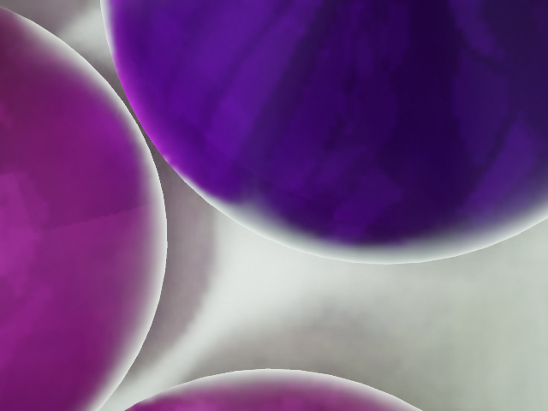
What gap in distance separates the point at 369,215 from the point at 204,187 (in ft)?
0.07

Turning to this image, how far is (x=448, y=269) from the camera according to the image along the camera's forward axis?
0.385 feet

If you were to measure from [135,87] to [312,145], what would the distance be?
25mm

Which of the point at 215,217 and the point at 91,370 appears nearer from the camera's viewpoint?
the point at 91,370

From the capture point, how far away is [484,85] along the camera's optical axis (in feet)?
0.20

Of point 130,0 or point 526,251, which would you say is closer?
point 130,0

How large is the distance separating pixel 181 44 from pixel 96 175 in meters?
0.02

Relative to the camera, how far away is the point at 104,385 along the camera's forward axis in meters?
0.09

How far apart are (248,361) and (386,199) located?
6.3 centimetres

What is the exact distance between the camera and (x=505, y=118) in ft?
0.21

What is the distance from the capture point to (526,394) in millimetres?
117

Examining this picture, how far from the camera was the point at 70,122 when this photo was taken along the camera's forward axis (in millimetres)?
78

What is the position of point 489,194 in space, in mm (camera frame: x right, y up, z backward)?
(24, 1, -70)

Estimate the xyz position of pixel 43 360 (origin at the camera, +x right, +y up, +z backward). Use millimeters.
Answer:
(-27, -18, -75)

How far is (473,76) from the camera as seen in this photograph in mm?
61

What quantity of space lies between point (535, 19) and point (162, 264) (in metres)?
0.06

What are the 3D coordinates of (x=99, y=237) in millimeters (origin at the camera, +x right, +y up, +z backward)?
(-21, -4, -78)

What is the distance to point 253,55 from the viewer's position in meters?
0.06

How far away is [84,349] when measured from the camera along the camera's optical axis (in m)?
0.08

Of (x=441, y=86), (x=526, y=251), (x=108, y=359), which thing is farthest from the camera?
(x=526, y=251)

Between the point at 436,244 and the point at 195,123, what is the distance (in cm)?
3.2

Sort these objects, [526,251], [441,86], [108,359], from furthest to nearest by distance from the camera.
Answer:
[526,251], [108,359], [441,86]
